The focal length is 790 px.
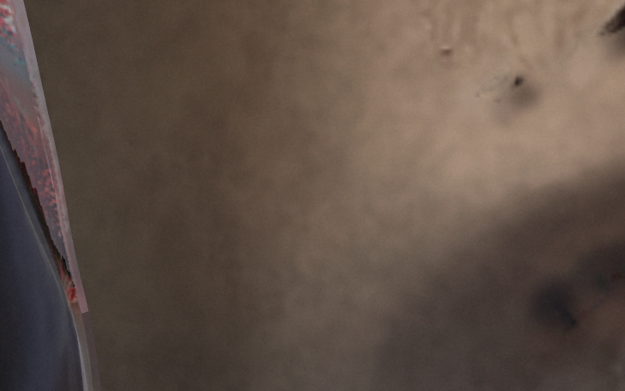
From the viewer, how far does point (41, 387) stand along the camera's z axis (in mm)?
384

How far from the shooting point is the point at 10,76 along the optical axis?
25.0 cm

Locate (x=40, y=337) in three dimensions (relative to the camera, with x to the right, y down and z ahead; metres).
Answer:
(-0.131, 0.068, 0.381)

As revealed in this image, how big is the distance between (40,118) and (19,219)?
0.138 m

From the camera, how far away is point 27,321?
0.399 m

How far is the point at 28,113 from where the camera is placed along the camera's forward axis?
0.257 meters

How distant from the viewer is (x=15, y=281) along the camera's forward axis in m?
0.404

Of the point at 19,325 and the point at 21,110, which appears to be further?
the point at 19,325

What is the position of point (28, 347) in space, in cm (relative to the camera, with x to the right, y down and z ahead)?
(-14.4, 7.7, 40.2)

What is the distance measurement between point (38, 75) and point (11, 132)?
0.027 metres

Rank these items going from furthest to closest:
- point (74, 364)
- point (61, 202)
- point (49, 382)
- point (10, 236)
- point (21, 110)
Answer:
point (10, 236), point (49, 382), point (74, 364), point (61, 202), point (21, 110)

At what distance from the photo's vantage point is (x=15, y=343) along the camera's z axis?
41.6cm

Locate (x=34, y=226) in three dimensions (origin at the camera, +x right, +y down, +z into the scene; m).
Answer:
(-0.105, 0.012, 0.298)

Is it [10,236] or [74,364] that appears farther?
[10,236]

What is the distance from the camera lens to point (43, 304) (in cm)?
36.7

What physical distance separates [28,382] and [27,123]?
195 millimetres

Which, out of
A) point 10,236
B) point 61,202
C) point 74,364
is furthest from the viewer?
point 10,236

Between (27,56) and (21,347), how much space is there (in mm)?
216

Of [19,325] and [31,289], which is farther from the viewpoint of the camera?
[19,325]

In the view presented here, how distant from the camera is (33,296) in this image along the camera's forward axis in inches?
15.00

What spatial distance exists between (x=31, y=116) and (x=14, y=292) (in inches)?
7.07

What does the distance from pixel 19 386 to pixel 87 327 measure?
0.139 metres

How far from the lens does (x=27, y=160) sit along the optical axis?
27.0 centimetres
